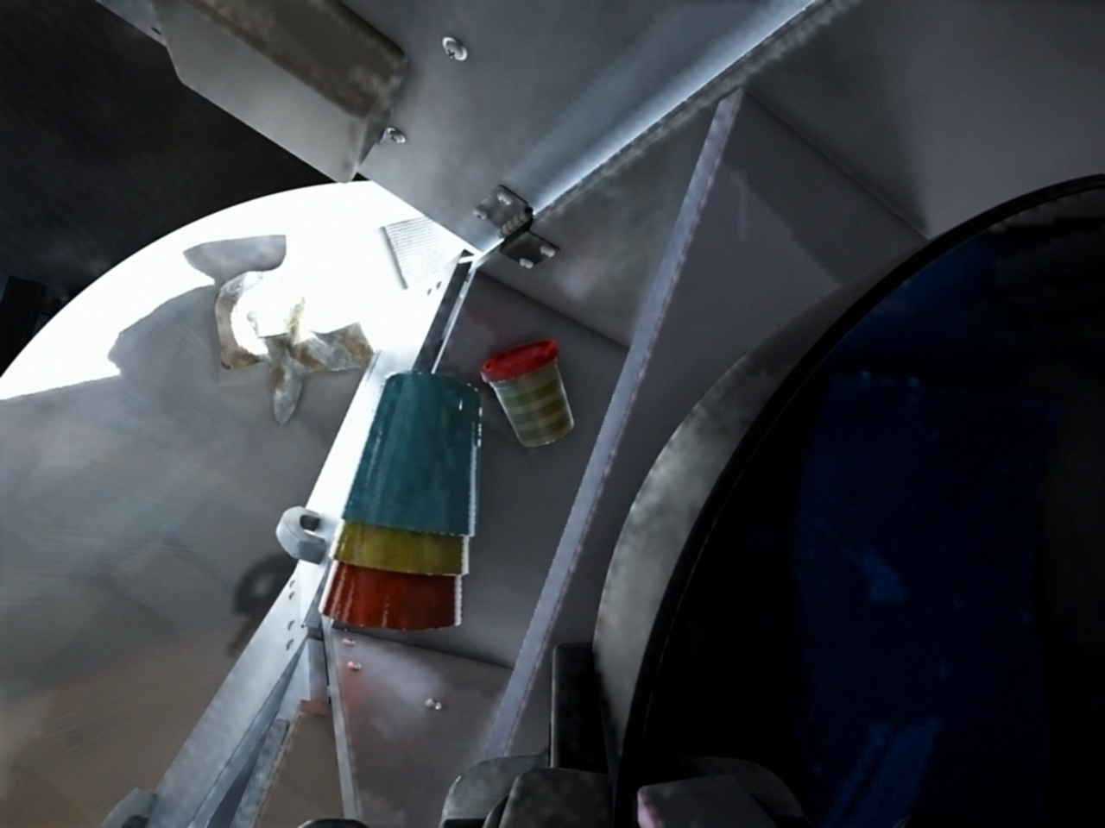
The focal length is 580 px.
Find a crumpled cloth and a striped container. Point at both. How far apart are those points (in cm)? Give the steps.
Crumpled cloth: pixel (288, 318), depth ≈ 60.2 cm
Striped container: pixel (533, 404), depth ≈ 34.9 cm
Offset in the image plane ≈ 28.0 cm
Depth offset = 60.2 - 34.9 = 25.3 cm
Straight-line distance = sqrt(offset in the image plane^2 + depth offset^2) = sqrt(28.0^2 + 25.3^2) = 37.7 cm
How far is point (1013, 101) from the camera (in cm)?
12.8
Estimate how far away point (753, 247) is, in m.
0.154
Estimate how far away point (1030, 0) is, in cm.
10.8
